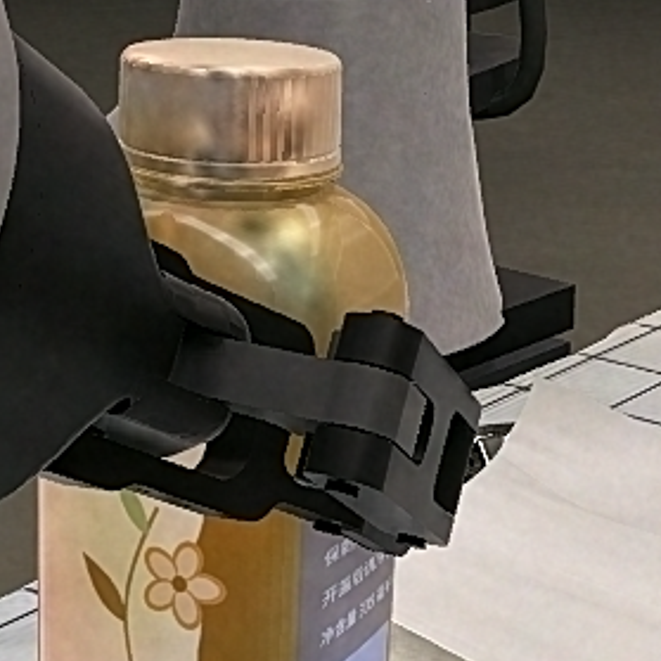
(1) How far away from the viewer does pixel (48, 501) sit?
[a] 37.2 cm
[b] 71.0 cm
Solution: [a]
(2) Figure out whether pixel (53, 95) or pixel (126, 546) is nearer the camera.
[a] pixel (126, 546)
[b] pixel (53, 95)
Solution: [b]
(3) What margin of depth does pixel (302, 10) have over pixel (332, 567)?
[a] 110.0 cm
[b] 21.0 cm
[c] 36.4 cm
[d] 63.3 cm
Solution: [c]
